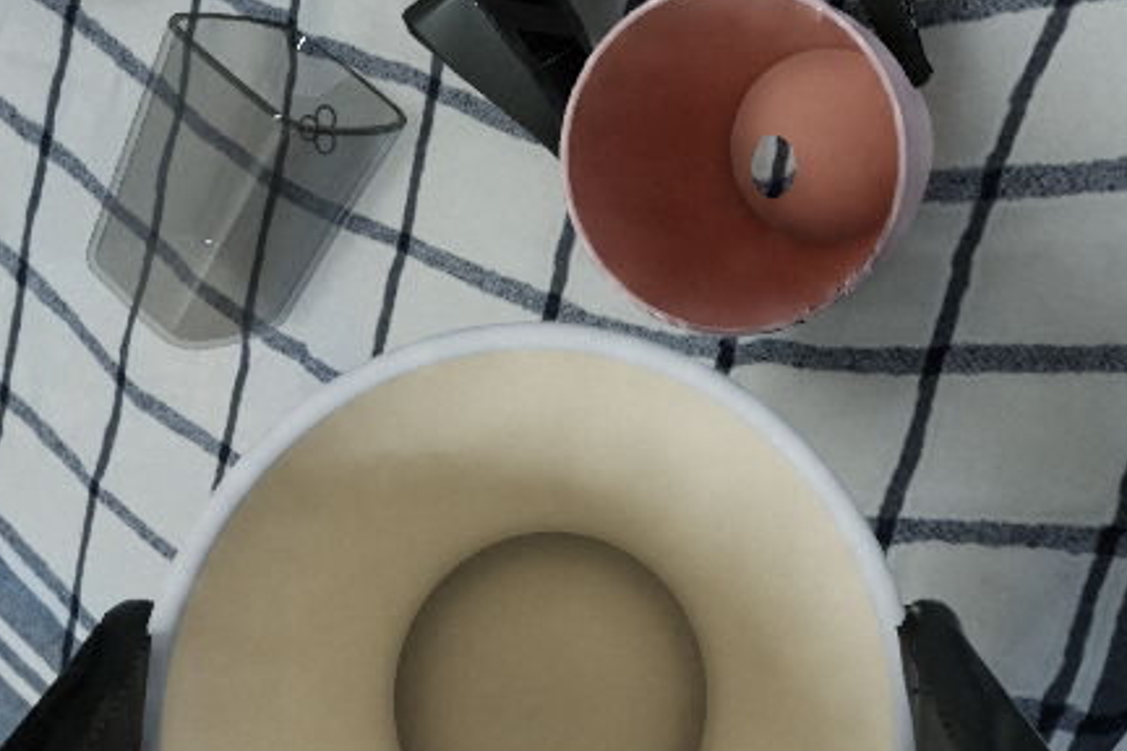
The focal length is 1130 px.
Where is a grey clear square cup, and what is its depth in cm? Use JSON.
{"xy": [220, 142], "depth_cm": 33.3}
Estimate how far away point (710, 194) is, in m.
0.316
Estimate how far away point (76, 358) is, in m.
0.454
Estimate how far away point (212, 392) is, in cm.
42.8
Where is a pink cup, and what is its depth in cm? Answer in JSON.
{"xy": [653, 160], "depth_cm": 28.8}
